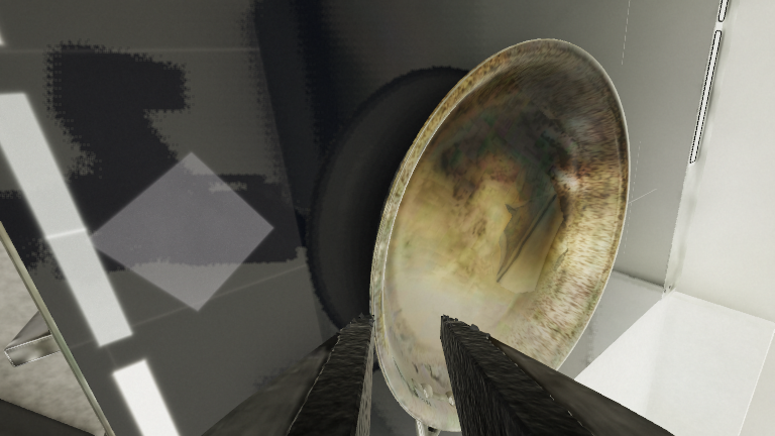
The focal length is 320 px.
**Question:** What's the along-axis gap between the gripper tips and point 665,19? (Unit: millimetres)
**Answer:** 208 millimeters

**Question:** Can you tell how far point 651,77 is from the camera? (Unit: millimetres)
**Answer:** 279 millimeters

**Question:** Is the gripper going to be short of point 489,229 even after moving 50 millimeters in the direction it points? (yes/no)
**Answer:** Yes

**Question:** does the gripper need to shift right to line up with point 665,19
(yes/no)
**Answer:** Yes

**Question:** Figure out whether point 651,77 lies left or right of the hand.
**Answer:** Right

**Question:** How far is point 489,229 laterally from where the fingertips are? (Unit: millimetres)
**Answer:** 57 millimeters to the right

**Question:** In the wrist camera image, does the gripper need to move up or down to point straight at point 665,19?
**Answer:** Up

